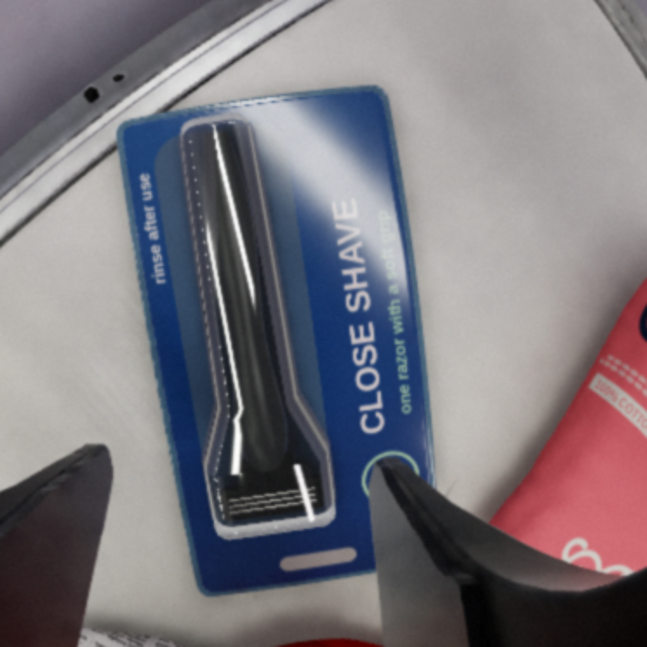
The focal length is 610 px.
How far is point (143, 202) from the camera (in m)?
0.22
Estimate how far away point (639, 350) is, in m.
0.20
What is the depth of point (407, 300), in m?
0.23
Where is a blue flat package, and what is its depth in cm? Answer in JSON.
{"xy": [258, 261], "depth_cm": 20.4}
